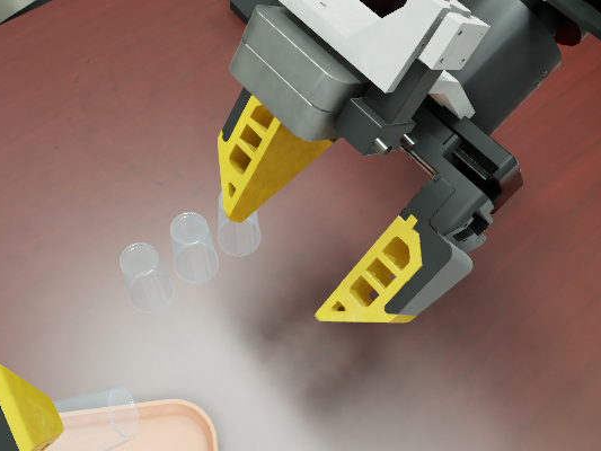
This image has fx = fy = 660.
A straight line from the surface at x=536, y=370 to the clear cup seen at x=185, y=228 would be 250 mm long.
The depth at the clear cup seen at x=185, y=228 is 420 mm.
The z-distance from the camera to the surface at x=81, y=160 is 501 mm.
In the real scene, the surface at x=81, y=160 and the surface at x=151, y=117 are separated by 64 mm, point to point.
The depth of the surface at x=151, y=117 is 522 mm.
The surface at x=166, y=222 sits 480 mm from the camera.
Seen from the camera, of the surface at x=99, y=123 and the surface at x=519, y=429 the further one is the surface at x=99, y=123.
The distance from the camera to the surface at x=536, y=370 is 444 mm.
